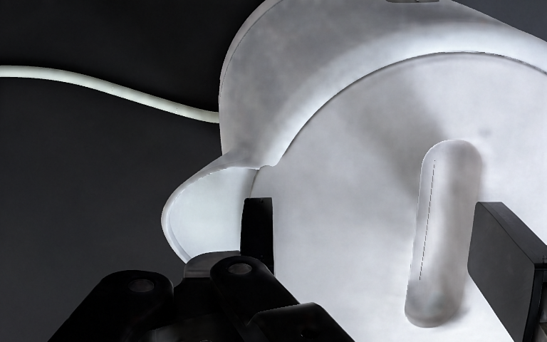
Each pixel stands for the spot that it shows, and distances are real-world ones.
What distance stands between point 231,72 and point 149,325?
0.19 metres

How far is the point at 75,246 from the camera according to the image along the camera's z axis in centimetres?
37.5

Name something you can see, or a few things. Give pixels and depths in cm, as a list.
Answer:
- white kettle power cord [45, 74]: 33.4 cm

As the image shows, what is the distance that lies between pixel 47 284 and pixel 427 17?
0.969ft

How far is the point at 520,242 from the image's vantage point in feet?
0.46

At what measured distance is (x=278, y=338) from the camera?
0.09 metres

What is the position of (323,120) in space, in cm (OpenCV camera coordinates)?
(1.4, -1.4, 17.2)

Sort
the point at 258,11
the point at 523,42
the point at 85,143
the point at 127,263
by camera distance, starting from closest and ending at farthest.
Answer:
the point at 523,42
the point at 258,11
the point at 85,143
the point at 127,263

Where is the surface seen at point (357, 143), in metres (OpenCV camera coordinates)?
(0.023, -0.008, 0.173)

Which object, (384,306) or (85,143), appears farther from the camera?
(85,143)

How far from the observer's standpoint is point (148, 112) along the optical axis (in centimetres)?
35.0

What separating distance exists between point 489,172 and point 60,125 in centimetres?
25.1

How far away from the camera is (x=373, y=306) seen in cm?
18.9

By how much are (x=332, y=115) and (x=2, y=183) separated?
10.04 inches

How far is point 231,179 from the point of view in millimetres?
182

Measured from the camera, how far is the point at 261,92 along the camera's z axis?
8.06 inches

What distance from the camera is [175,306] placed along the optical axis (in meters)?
0.12

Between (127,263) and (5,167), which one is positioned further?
(127,263)
